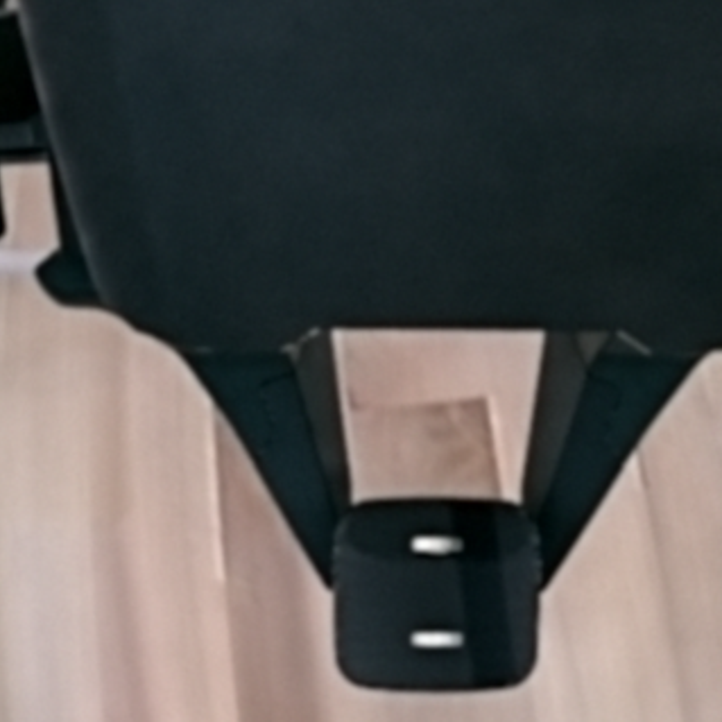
Is the black usb charger plug seen at (431, 562) more distant from the camera than 3 inches? yes
What is the distance between the camera and the spot at pixel (261, 5)? Answer in a sentence. In this image, the depth of the spot at pixel (261, 5) is roughly 1.2 inches.
How far into the scene is the spot at pixel (383, 44), counting from the camera? Answer in a sentence. Measured from the camera, the spot at pixel (383, 44) is 1.2 inches away.
Camera-to-spot at pixel (107, 641) range? Answer in a sentence. Looking through the camera, the spot at pixel (107, 641) is about 10.1 inches away.
